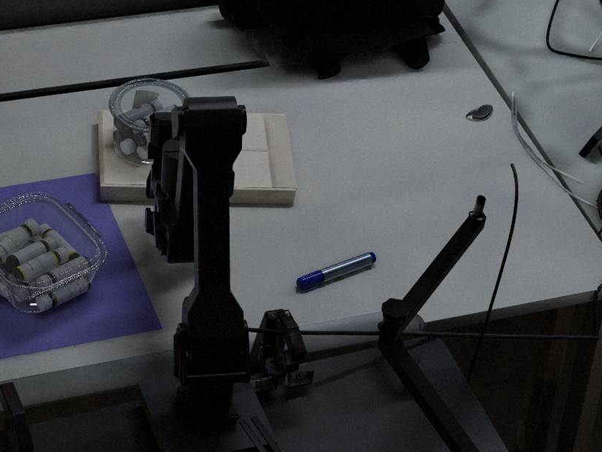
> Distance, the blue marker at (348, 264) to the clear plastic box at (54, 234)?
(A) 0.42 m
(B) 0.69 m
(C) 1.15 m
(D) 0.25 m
(A)
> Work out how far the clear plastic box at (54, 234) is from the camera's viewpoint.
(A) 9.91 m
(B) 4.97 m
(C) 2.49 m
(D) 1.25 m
(C)
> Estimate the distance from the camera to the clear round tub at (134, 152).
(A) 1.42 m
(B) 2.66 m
(B)
